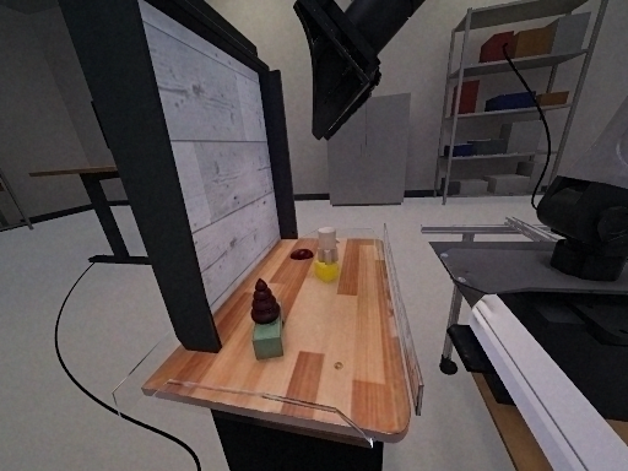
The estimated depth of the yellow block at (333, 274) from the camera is 380 millimetres.
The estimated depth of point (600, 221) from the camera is 251 millimetres.
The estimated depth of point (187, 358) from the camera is 255 millimetres.
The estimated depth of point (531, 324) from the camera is 433 millimetres.
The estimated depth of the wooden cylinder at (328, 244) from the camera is 362 millimetres.
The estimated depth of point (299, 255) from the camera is 460 millimetres.
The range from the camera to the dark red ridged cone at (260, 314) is 250 millimetres.
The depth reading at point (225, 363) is 246 millimetres.
